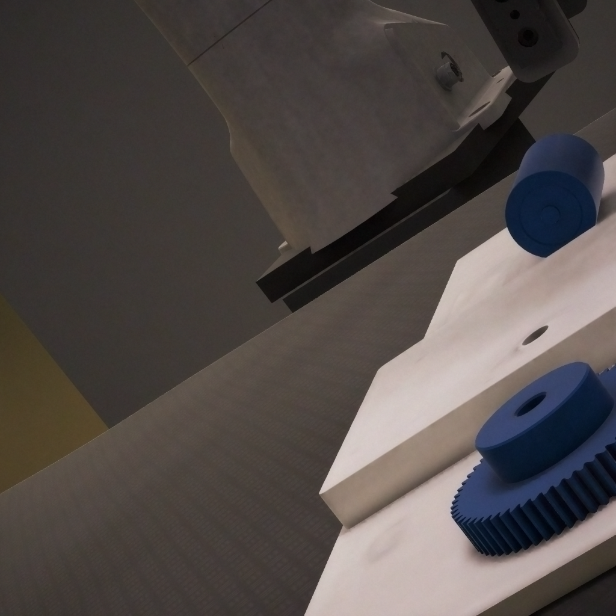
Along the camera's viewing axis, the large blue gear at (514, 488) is 40cm out.
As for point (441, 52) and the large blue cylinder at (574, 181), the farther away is point (441, 52).
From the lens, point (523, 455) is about 40cm away.
